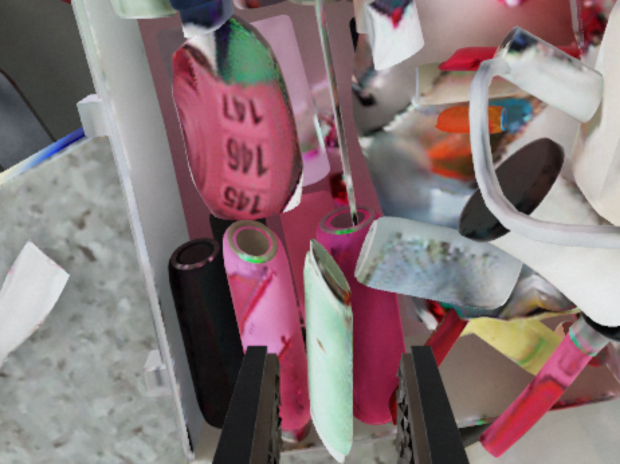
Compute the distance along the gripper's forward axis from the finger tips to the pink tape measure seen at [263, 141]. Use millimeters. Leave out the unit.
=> 21
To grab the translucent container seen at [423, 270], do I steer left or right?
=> right
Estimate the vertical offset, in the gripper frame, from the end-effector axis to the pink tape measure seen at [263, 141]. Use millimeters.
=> up: 50
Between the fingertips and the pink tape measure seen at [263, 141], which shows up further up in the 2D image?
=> the pink tape measure seen at [263, 141]
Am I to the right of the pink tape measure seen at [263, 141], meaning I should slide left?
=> yes
